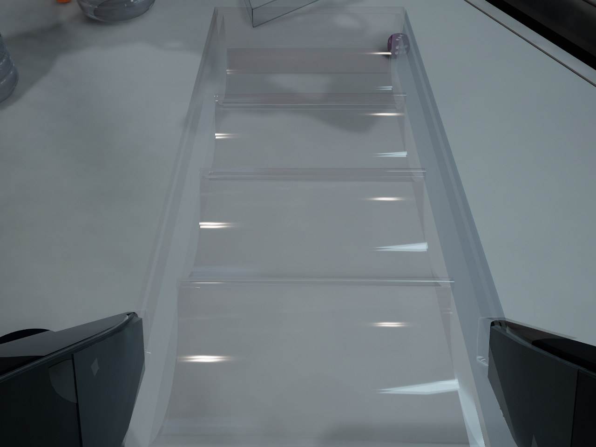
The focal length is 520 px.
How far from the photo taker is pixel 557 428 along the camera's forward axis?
79 mm

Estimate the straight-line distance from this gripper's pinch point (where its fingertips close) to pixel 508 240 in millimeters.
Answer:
188

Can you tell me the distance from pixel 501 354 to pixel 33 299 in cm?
21.7

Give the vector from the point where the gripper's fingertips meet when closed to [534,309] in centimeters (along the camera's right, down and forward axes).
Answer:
(10.3, 1.4, 12.9)

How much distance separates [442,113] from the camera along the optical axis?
1.105ft

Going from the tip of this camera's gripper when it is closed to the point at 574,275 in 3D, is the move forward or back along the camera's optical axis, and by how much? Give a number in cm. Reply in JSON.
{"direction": "forward", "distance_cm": 14.1}

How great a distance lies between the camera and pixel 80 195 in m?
0.29

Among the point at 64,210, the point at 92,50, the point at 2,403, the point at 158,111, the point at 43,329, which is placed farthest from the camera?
the point at 92,50

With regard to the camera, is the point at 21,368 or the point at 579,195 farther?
the point at 579,195

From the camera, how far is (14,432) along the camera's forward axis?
0.06m

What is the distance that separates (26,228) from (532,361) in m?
0.26

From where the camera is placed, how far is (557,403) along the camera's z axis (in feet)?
0.26

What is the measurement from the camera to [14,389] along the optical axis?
0.06 metres

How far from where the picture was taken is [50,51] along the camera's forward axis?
0.40 meters

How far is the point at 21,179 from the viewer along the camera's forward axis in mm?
299

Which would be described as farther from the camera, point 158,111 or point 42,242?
point 158,111

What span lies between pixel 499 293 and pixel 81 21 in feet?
1.26

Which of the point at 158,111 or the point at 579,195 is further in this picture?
the point at 158,111

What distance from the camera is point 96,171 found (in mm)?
303

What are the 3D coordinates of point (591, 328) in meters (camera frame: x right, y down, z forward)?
(0.128, 0.046, 0.229)

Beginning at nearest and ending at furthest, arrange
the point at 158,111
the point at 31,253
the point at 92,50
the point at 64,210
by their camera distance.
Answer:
the point at 31,253
the point at 64,210
the point at 158,111
the point at 92,50

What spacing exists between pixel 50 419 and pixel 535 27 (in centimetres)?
44.6

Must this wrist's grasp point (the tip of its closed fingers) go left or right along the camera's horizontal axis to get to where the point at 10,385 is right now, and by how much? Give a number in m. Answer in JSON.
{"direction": "left", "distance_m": 0.038}

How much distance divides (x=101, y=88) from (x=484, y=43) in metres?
0.28

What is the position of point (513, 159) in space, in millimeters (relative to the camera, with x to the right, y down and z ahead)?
(126, -37, 305)

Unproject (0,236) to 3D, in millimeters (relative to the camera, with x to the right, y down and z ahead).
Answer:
(-153, 7, 269)
